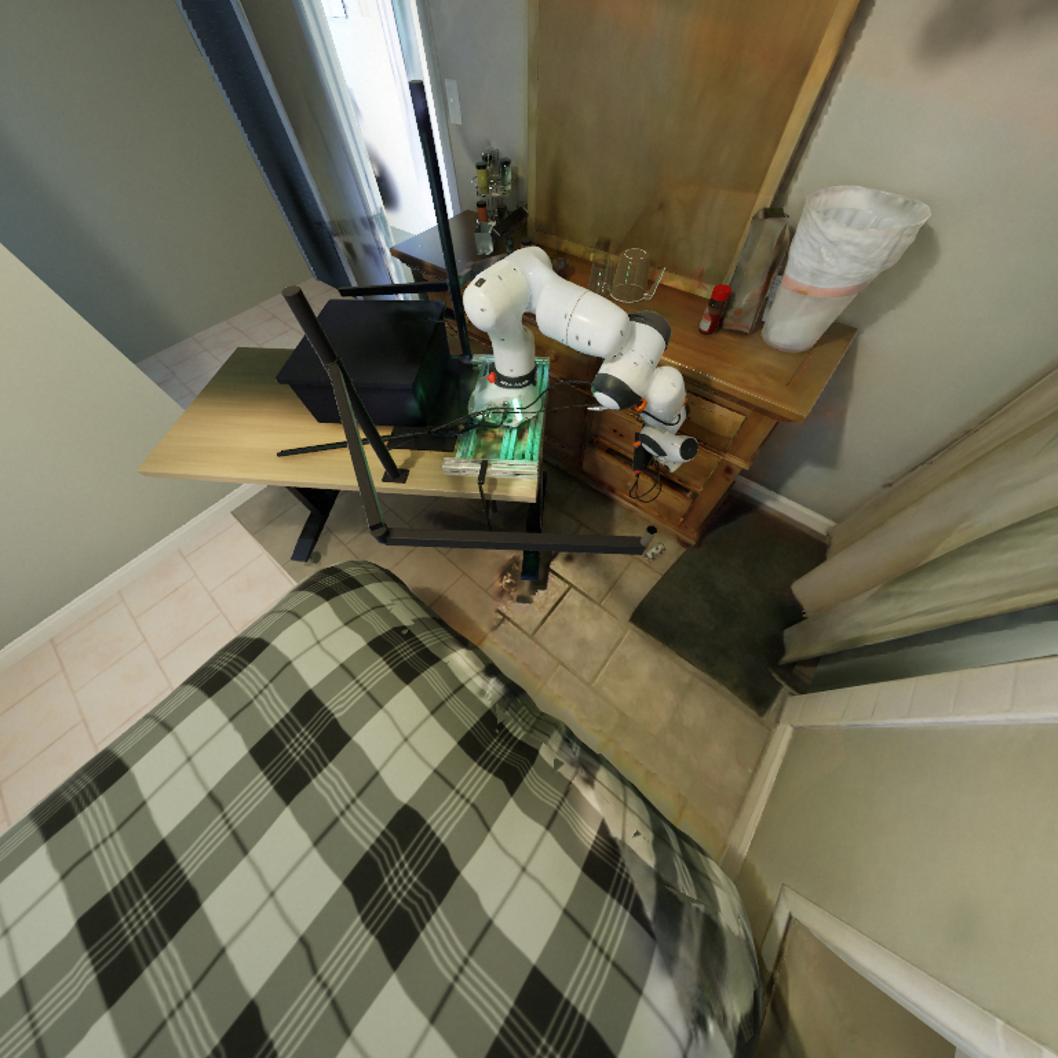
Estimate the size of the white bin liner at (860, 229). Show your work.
True size ≈ 26.9 cm
Edges: (843, 295), (871, 188)
Apparent size = √((871 - 843)² + (295 - 188)²) = 111 px
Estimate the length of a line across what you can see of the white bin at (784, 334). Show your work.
True size ≈ 16.2 cm
Edges: (803, 351), (811, 296)
Apparent size = √((811 - 803)² + (351 - 296)²) = 56 px
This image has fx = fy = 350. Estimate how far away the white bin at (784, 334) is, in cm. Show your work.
Distance = focal length · true size / apparent size = 350 · 16.2 / 56 = 101.2 cm
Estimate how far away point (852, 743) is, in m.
0.995
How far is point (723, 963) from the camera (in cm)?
59.7
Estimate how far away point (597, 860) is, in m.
0.644
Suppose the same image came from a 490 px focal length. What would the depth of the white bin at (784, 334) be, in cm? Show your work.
Distance = focal length · true size / apparent size = 490 · 16.2 / 56 = 141.8 cm
